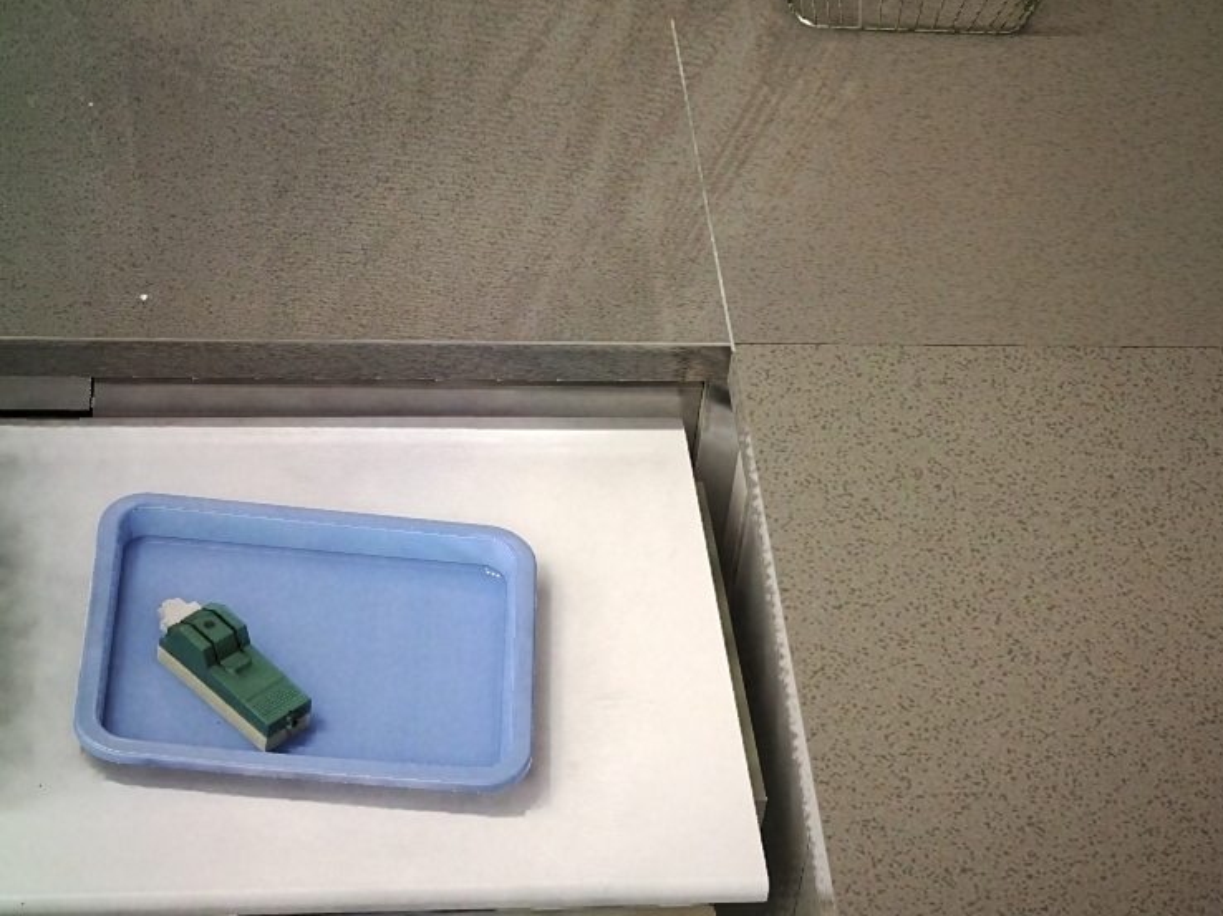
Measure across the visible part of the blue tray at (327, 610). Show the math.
Actual size ≈ 32.5 cm
Opposite edges: (84, 622), (535, 665)
Size in pixels = √((535 − 84)² + (665 − 622)²) = 453 px
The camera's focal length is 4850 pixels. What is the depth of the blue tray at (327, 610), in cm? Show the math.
Depth = focal length × actual size ÷ size in pixels = 4850 × 32.5 ÷ 453 = 348.0 cm
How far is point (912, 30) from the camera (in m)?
4.002
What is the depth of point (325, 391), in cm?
370.2
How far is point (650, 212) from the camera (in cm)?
379.4
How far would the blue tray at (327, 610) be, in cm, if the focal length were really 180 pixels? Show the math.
Depth = focal length × actual size ÷ size in pixels = 180 × 32.5 ÷ 453 = 12.9 cm
